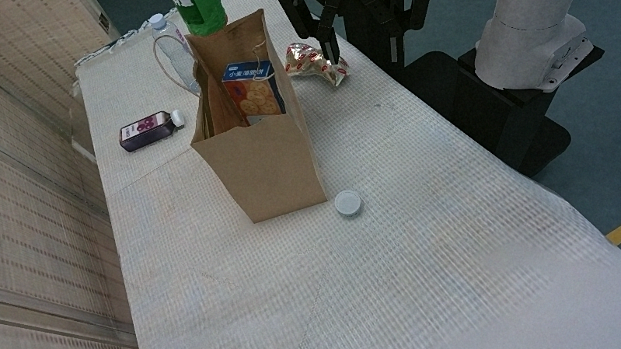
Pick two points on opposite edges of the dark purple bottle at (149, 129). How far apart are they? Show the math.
Actual size ≈ 13.9 cm
Edge pixels: (119, 142), (171, 120)
Size in pixels = √((171 - 119)² + (142 - 120)²) = 56 px
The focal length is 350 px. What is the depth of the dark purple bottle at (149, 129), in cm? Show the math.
Depth = focal length × actual size / size in pixels = 350 × 13.9 / 56 = 86.9 cm
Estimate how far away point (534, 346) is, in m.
0.485
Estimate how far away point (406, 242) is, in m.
0.608
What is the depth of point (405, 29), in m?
0.339
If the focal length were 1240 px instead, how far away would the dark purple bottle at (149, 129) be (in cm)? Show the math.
Depth = focal length × actual size / size in pixels = 1240 × 13.9 / 56 = 307.8 cm
